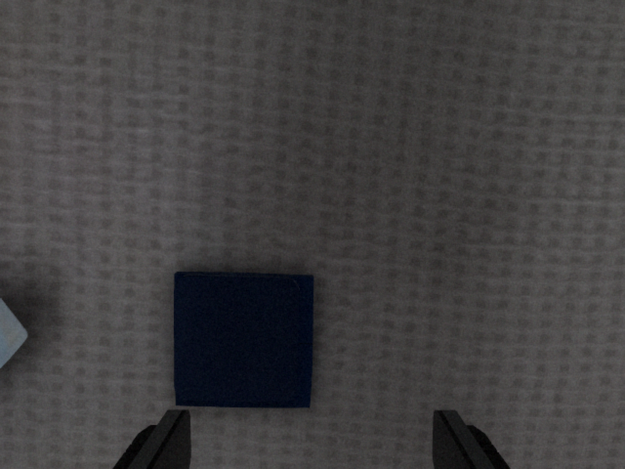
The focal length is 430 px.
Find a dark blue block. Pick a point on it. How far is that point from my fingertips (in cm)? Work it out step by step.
Where the fingertips would meet: pixel (311, 426), depth ≈ 15.8 cm
Dark blue block: pixel (233, 343), depth ≈ 20.2 cm
Ahead = object depth - fingertip depth = 20.2 - 15.8 = 4.4 cm
Right of the fingertips ≈ -3.6 cm
Down from the fingertips ≈ -1.9 cm
Distance = √(ahead² + right² + down²) = √(4.4² + (-3.6)² + (-1.9)²) = 6.0 cm
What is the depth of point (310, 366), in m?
0.210
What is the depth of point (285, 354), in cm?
20.4
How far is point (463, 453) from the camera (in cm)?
12.3
